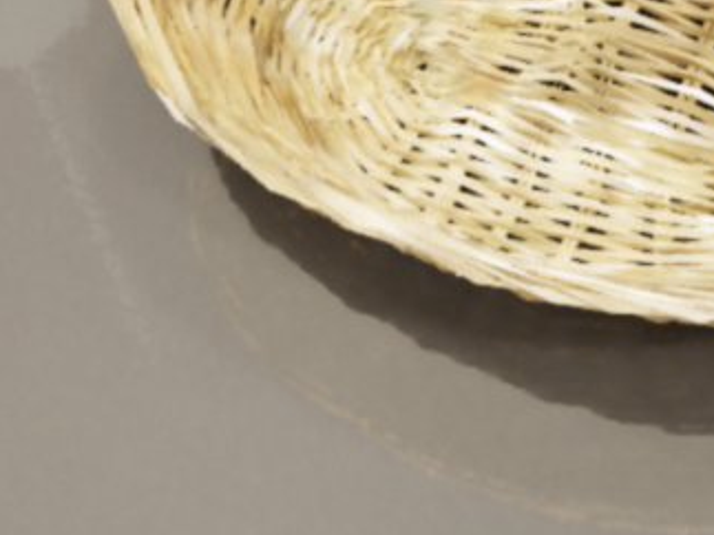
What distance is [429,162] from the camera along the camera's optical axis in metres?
0.49

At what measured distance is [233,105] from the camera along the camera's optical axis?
1.535 ft

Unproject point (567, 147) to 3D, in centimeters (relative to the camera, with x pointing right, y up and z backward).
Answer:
(5.2, 3.0, -48.7)

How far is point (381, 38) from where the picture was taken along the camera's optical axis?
1.673 ft

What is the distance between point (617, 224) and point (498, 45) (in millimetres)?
61

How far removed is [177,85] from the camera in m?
0.44

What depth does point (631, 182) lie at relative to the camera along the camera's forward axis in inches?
18.90

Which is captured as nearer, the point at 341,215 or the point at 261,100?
the point at 341,215

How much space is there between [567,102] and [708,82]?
36 mm

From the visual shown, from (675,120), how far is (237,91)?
0.11m

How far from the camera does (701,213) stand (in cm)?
47.4

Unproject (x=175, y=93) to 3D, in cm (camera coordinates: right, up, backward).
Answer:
(-4.0, 3.9, -44.0)

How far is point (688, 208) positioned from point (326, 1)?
4.42 inches

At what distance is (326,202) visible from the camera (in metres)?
0.42

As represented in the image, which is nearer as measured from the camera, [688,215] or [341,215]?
[341,215]

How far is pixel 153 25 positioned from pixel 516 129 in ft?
0.32

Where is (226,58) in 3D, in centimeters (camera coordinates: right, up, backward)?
(-3.2, 5.1, -48.1)

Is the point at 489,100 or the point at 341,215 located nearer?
the point at 341,215

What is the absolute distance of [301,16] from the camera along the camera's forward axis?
1.681ft

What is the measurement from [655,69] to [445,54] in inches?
2.12

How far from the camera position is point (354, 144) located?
49.5cm
